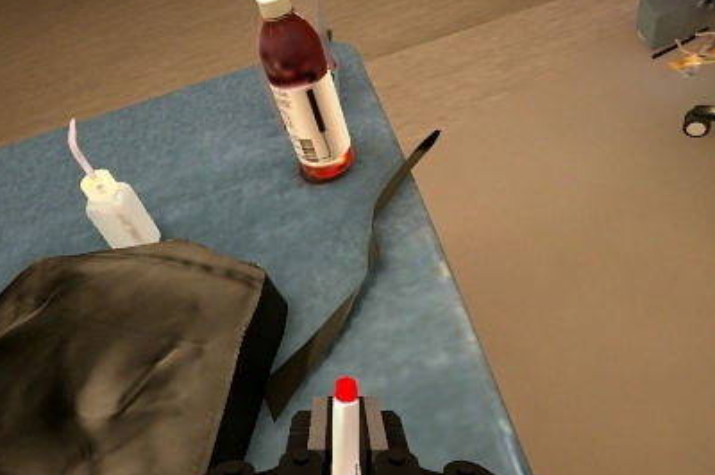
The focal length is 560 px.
- The red drink bottle at pixel column 297, row 100: still ahead of the fingertips after they advance 7 in in the direction they face? Yes or no?
- Yes.
- Looking at the image, how far left or right of the fingertips is the red drink bottle at pixel column 297, row 100?
- 1.6 in to the left, more or less.
- Along the gripper frame's vertical axis, how far is the red drink bottle at pixel column 297, row 100 from where the gripper points?
- You need 5.5 in up.
